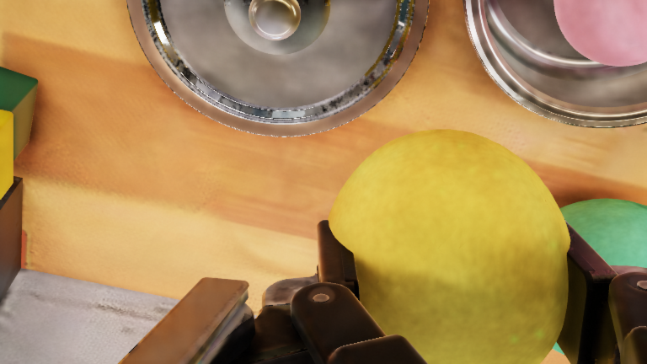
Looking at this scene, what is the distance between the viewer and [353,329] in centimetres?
10.7

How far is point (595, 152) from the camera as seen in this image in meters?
0.253

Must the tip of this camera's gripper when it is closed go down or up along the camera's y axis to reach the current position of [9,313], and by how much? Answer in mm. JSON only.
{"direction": "down", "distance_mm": 38}

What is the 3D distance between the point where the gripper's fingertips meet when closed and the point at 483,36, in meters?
0.070

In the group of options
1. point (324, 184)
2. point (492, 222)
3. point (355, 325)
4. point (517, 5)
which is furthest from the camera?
point (324, 184)

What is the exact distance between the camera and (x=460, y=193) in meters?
0.132

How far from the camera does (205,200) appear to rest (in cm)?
26.9

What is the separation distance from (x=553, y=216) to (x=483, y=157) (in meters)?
0.019

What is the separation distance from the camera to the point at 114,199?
0.269 meters

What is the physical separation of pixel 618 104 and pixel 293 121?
0.111 metres

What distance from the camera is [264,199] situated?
26.8 cm

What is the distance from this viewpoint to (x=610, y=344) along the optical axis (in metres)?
0.124

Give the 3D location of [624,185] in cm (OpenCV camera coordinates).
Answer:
(11.9, 0.2, 26.1)

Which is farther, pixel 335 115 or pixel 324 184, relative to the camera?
pixel 324 184

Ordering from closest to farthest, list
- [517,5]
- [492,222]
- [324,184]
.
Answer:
[492,222]
[517,5]
[324,184]

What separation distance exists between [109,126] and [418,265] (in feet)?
0.528

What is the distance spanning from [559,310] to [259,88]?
139 mm

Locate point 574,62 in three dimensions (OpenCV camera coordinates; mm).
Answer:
(88, -42, 232)

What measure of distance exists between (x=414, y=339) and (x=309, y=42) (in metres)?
0.124

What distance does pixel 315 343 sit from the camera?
4.16 inches

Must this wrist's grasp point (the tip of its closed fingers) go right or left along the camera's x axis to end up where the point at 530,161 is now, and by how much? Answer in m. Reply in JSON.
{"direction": "right", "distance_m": 0.052}

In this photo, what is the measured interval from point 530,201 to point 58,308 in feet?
0.707

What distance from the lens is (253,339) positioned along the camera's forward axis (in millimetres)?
116

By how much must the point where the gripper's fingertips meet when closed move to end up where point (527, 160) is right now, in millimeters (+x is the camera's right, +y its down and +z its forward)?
(51, -24, 88)

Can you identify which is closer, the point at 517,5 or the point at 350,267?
the point at 350,267

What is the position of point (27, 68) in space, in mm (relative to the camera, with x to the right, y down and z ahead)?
(-107, -41, 238)

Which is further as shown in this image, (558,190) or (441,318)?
(558,190)
